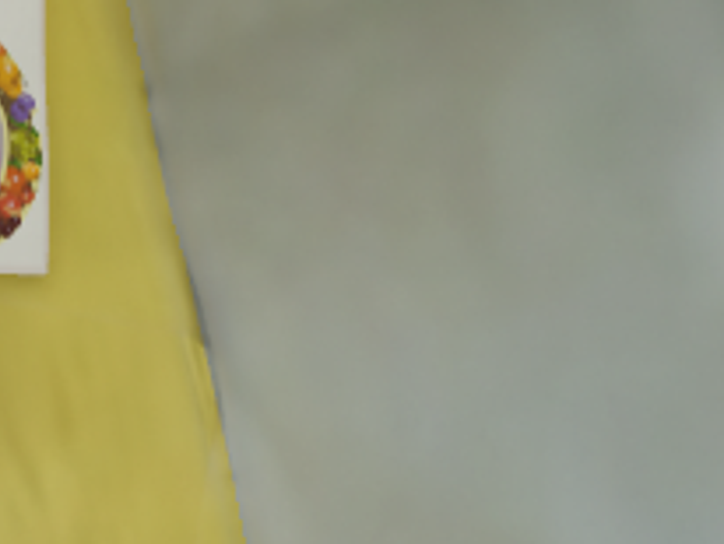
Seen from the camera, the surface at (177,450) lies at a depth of 10.8 inches.
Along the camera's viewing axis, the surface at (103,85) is 10.3 inches out.
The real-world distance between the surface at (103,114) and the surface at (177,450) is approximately 4.5 inches.
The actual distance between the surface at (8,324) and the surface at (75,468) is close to 2.0 inches.
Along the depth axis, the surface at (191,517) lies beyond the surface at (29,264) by 1.6 inches.
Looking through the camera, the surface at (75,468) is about 9.8 inches away.
